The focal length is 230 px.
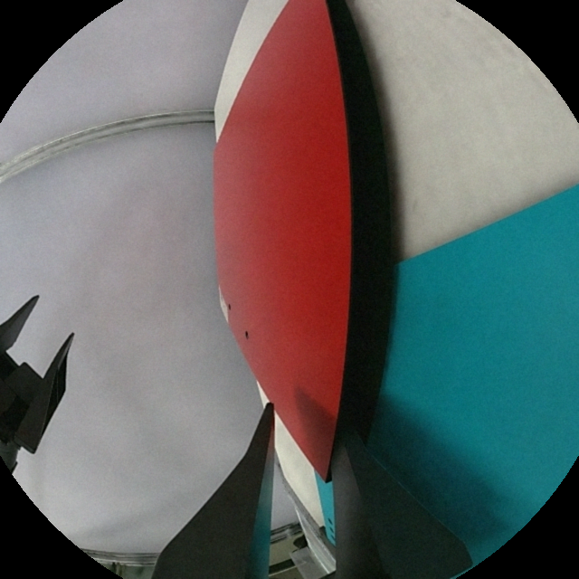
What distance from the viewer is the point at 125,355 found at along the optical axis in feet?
1.015

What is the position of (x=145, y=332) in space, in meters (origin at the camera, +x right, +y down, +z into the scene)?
(-0.240, 0.072, 0.326)

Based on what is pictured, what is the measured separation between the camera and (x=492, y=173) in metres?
0.033

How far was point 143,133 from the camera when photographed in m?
0.311

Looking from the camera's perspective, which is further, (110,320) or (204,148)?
(204,148)

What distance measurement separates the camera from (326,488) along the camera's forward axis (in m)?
0.124

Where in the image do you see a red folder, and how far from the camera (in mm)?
[331, 256], 62 mm

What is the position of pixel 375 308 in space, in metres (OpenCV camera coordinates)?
(0.027, 0.006, 0.067)

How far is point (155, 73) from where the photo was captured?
20.2 centimetres

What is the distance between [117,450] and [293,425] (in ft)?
1.504

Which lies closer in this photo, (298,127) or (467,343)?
(467,343)

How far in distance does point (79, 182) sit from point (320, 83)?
0.473 meters

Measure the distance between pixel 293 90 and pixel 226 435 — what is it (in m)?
0.492

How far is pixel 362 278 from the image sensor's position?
0.233 ft

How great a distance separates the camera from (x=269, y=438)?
0.216ft

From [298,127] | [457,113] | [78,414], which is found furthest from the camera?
[78,414]

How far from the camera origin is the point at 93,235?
28.6cm

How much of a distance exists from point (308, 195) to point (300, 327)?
47 mm
